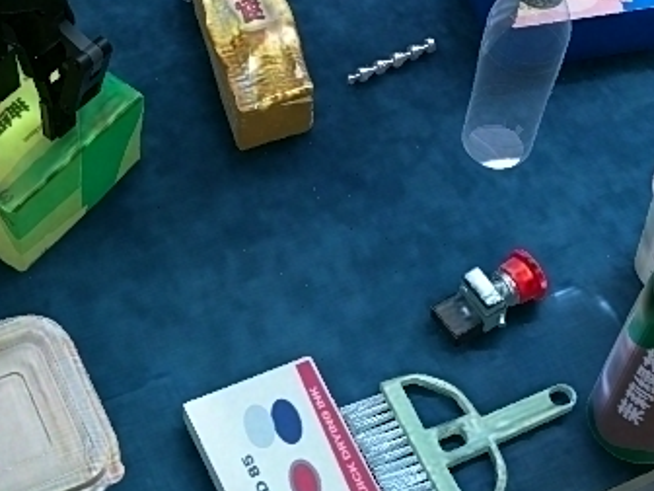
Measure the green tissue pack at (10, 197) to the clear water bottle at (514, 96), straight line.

341 millimetres.

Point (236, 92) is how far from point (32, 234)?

177 millimetres.

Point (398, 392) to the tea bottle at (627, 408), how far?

147 millimetres.

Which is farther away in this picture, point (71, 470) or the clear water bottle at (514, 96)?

The clear water bottle at (514, 96).

